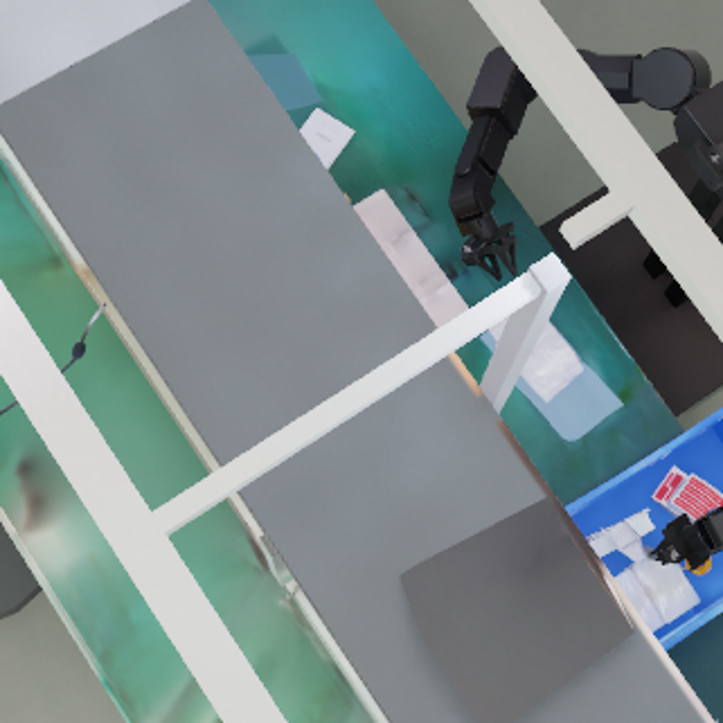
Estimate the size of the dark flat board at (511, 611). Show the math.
Physical span ≈ 31.1 cm
Opposite edges: (437, 662), (592, 558)
Apparent span = sqrt((592 - 437)^2 + (662 - 558)^2) = 187 px
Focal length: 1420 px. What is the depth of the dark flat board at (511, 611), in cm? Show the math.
Distance from the camera = focal length * physical span / apparent span = 1420 * 31.1 / 187 = 236.2 cm
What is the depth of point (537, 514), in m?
2.405
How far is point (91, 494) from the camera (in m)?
1.716
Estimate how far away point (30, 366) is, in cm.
174.9
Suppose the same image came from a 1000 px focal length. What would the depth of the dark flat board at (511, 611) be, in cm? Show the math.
Distance from the camera = focal length * physical span / apparent span = 1000 * 31.1 / 187 = 166.3 cm
